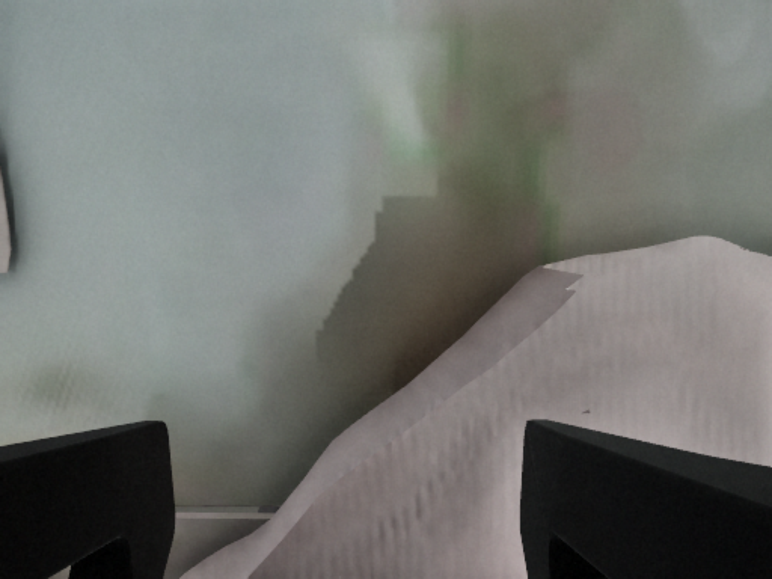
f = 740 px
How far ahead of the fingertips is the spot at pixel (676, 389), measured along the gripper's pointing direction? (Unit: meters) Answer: 0.036
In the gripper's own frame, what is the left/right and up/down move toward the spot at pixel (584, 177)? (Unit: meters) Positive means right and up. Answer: (0.047, 0.024)
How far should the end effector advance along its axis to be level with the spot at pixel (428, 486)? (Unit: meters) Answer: 0.043
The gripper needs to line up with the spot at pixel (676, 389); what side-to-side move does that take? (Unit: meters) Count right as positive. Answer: 0.053
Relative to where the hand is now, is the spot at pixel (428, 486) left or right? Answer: right
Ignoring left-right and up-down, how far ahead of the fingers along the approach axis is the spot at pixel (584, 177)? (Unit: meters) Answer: 0.081
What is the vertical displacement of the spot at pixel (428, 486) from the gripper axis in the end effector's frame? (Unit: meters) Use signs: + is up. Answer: -0.028
